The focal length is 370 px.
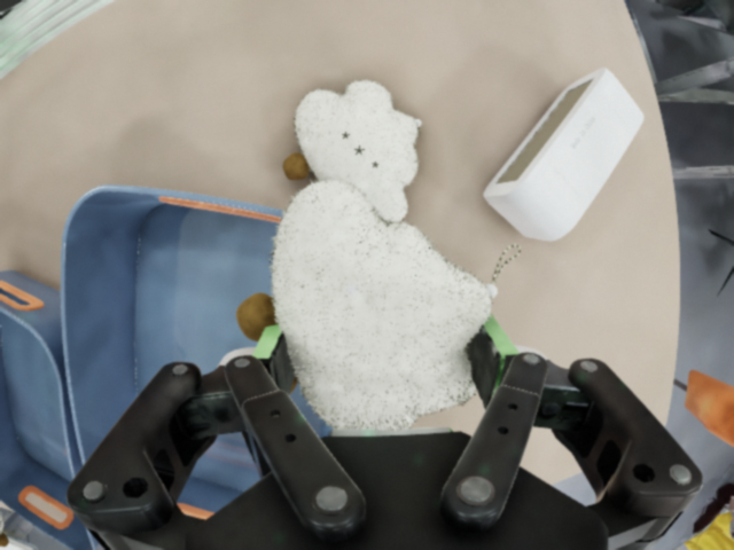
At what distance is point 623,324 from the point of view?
0.296 m

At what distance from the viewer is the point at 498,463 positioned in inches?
2.40

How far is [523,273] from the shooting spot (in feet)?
0.928

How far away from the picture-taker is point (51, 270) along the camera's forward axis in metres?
0.267

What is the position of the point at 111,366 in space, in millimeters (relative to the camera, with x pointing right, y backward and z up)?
(-205, -239, -73)

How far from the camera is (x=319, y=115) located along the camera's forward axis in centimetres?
22.0

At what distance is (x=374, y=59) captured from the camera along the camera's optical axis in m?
0.250

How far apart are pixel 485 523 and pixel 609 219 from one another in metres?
0.315

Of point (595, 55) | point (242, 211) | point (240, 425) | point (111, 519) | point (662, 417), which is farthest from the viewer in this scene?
point (662, 417)

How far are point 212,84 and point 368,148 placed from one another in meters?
0.146

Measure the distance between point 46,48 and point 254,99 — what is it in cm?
27.2

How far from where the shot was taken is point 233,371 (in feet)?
0.319

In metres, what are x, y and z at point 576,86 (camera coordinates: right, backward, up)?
(0.164, -0.228, 0.148)

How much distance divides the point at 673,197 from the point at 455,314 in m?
0.336

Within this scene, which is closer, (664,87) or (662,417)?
(662,417)

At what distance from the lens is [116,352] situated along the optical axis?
0.244 m

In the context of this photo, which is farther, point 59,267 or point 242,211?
point 59,267

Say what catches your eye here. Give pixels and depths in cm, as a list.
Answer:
- white plush (401, 313): 11.4 cm
- white digital clock (588, 147): 19.8 cm
